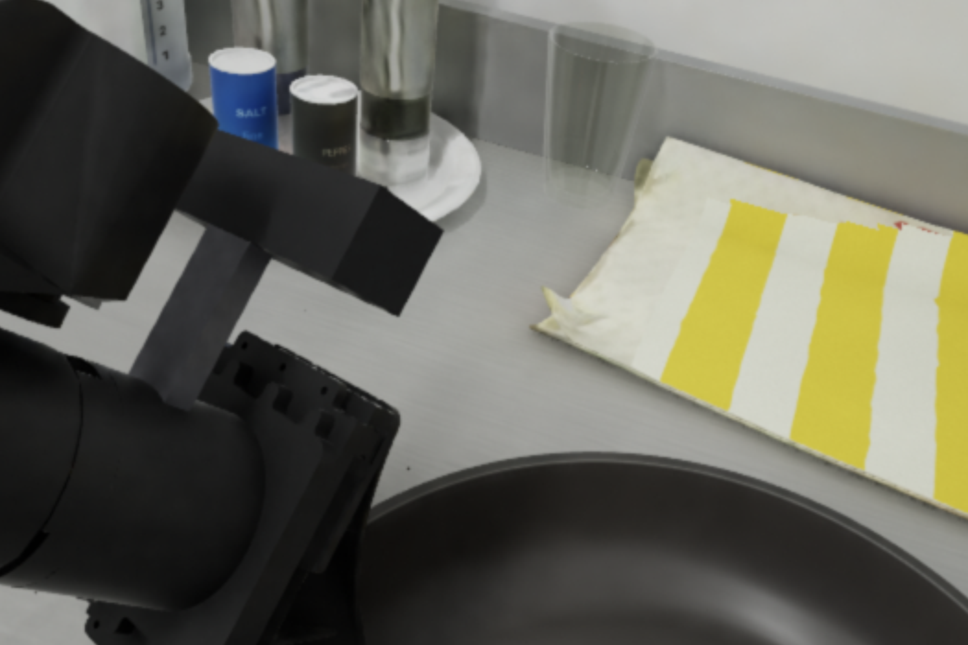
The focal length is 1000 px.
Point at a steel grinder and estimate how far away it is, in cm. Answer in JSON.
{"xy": [399, 117], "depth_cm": 67.6}
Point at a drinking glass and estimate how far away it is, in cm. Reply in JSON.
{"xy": [579, 85], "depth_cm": 65.7}
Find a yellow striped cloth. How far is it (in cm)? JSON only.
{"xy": [779, 266], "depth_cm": 68.4}
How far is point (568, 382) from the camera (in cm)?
56.5
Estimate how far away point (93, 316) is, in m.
0.558
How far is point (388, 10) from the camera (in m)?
0.631
